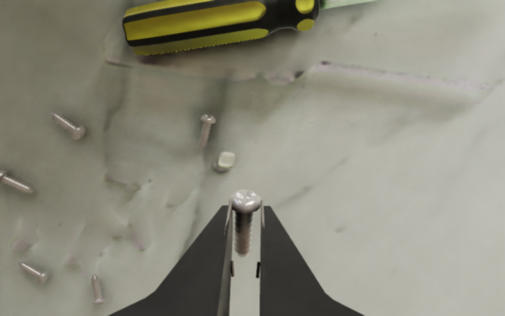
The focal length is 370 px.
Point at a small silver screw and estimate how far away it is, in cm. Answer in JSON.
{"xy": [249, 201], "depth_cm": 6.6}
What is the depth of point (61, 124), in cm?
15.0
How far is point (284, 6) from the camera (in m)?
0.126
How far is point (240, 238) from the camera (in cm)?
7.0
